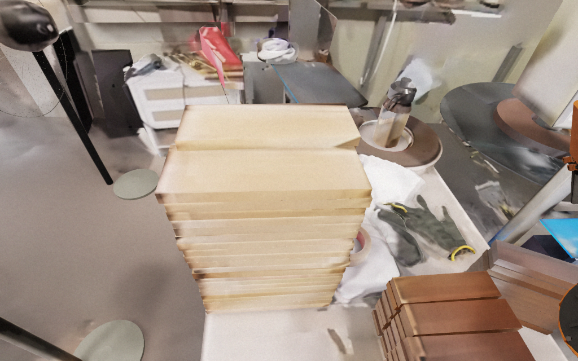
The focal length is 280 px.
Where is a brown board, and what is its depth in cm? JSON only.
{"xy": [503, 250], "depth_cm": 50.7}
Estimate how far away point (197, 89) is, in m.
1.850
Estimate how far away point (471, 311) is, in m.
0.448
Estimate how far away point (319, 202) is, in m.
0.348
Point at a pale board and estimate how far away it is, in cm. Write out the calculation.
Position in the image: (196, 258)
Opposite edges: (184, 258), (349, 254)
Size in the image = √((349 − 184)² + (258 − 254)²) = 165 px
Real size ≈ 25.5 cm
Depth = focal length × real size ÷ size in the image = 280 × 25.5 ÷ 165 = 43.3 cm
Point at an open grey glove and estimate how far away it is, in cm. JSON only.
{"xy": [419, 217], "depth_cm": 76.0}
